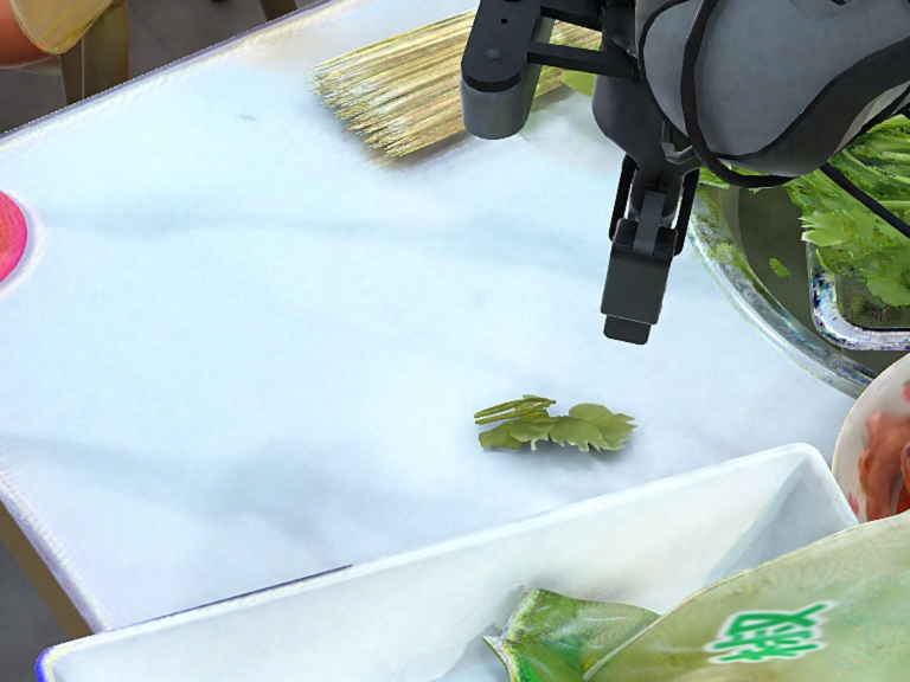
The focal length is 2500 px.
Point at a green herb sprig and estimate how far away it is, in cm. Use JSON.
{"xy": [585, 430], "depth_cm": 131.3}
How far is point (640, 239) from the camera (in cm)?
110.5
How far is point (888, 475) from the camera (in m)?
1.29
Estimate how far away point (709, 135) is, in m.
0.92
